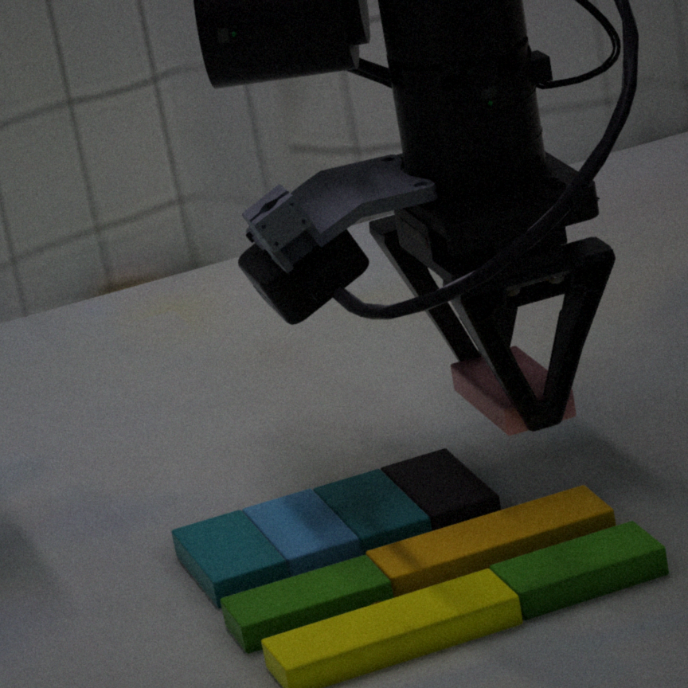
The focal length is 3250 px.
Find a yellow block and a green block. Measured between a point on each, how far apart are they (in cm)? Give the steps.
Yellow block: pixel (491, 602), depth ≈ 124.0 cm
Green block: pixel (615, 547), depth ≈ 126.5 cm
Offset in the image plane ≈ 5.4 cm
Depth offset = 126.5 - 124.0 = 2.5 cm
Straight-line distance = sqrt(offset in the image plane^2 + depth offset^2) = sqrt(5.4^2 + 2.5^2) = 6.0 cm
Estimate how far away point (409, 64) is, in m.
1.305
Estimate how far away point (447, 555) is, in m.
1.287
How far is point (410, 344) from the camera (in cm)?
154.3
